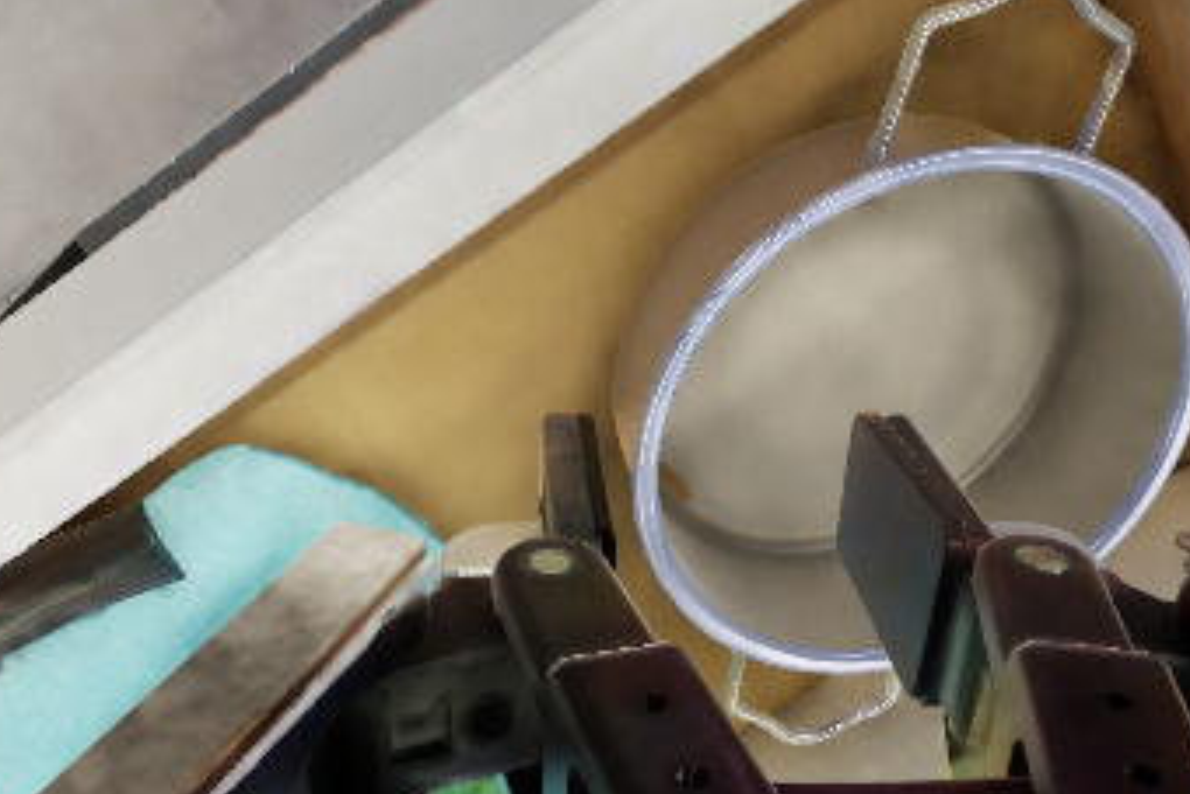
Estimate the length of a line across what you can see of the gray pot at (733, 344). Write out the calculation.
Real size ≈ 9.3 cm
Opposite edges: (644, 543), (1150, 192)
Size in the image = √((1150 - 644)² + (543 - 192)²) = 616 px
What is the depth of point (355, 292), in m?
0.14
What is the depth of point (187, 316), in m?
0.14
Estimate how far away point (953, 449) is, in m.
0.25
